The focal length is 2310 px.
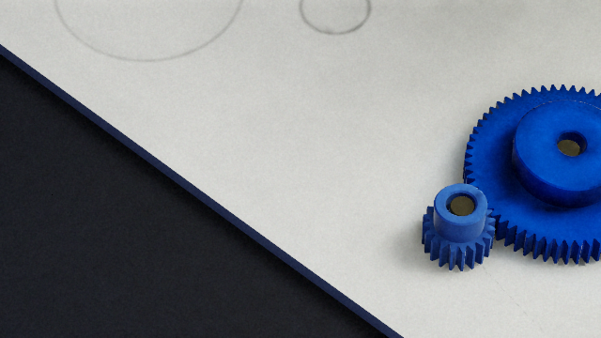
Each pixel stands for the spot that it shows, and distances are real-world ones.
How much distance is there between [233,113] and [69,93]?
0.053 meters

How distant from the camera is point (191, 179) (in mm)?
716

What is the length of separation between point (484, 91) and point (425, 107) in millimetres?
20

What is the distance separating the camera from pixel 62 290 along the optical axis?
2.295ft

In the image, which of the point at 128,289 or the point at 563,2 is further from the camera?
the point at 563,2

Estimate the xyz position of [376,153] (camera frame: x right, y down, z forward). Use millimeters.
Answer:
(24, -5, 722)

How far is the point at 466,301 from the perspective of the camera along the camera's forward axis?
0.690m

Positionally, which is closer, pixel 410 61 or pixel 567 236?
pixel 567 236

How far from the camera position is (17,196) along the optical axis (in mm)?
720

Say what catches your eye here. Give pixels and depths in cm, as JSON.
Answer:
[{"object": "small blue gear", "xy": [477, 226], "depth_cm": 68.5}]

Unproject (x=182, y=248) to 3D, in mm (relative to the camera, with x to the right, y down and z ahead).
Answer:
(-36, 24, 709)

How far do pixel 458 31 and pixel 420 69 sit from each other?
0.067ft

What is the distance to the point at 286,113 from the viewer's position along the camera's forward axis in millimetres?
731

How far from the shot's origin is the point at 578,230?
0.693 m

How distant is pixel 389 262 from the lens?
0.698 m

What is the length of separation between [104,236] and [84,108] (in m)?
0.047

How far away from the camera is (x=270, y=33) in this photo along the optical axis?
2.462ft
